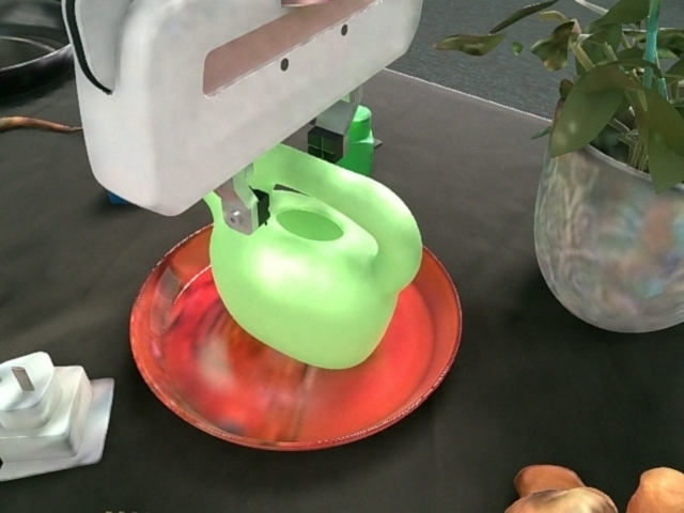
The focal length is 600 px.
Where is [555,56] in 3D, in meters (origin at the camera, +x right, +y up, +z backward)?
(0.099, 0.093, -0.281)

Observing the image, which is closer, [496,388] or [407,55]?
[496,388]

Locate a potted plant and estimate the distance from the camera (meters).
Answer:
[634, 238], 0.309 meters

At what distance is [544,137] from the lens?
573 millimetres

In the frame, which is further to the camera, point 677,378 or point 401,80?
point 401,80

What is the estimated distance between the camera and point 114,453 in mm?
314

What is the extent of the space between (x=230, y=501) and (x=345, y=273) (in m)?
0.126

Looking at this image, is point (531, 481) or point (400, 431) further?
point (400, 431)

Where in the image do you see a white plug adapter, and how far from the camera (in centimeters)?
(77, 408), 31.3 centimeters

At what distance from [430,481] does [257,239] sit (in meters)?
0.154

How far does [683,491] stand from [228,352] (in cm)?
24.2

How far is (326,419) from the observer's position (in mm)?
330

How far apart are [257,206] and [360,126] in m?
0.226

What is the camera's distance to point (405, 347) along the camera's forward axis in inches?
14.54

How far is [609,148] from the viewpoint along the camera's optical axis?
1.137 ft

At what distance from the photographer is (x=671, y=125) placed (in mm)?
254

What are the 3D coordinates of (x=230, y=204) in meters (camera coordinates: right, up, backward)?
(-0.052, 0.024, -0.282)

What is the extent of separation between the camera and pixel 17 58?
670mm

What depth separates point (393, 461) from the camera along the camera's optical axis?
31.5 centimetres
